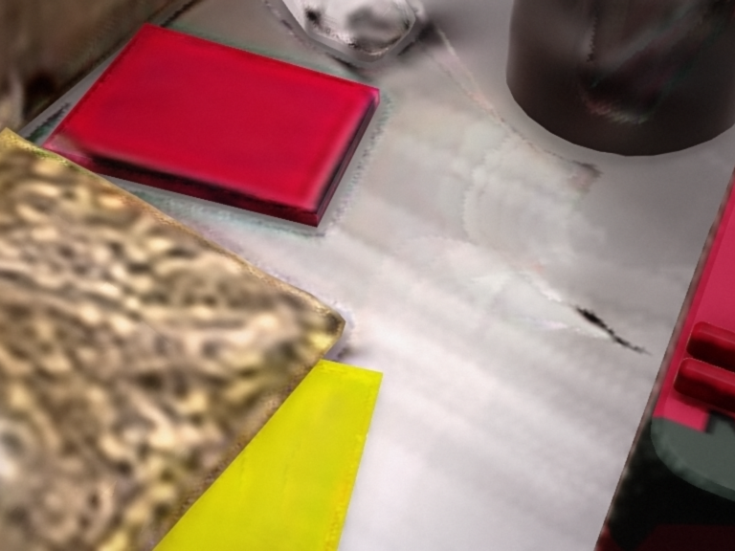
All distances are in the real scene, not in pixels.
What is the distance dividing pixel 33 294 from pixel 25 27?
0.122 meters

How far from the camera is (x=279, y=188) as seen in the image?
366 mm

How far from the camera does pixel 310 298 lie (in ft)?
1.096

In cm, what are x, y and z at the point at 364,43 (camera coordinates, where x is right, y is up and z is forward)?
(-0.1, 9.8, 42.2)

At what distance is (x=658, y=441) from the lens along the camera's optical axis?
15.4 centimetres

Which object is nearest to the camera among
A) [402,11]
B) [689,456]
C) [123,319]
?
[689,456]

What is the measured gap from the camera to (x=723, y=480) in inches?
5.85

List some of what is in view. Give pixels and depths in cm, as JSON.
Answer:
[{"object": "red flat block", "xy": [176, 101], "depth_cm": 39.9}]

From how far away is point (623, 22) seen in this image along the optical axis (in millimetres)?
336

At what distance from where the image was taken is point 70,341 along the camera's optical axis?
0.989 ft

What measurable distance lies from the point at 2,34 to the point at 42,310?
122 millimetres

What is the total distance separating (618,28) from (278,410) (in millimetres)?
171

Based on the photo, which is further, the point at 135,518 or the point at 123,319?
the point at 123,319

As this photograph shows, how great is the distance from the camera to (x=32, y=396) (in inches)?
10.99

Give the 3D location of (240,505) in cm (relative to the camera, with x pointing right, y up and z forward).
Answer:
(-3.7, -6.7, 29.0)

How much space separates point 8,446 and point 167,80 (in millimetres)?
188

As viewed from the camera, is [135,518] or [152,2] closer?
[135,518]

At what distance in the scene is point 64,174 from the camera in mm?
369
